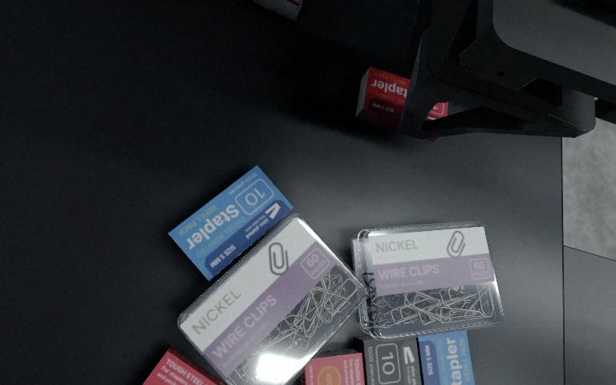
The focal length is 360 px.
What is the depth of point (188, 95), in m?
0.19
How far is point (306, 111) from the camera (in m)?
0.20
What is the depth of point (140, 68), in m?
0.18
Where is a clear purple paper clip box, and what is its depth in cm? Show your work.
Position in the image: (443, 273)
Edges: (418, 224), (434, 335)
Size in the image = √((434 - 418)² + (335 - 224)²) = 112 px
Real size ≈ 5.0 cm
Distance from the camera = focal length × real size / size in the image = 360 × 5.0 / 112 = 16.1 cm
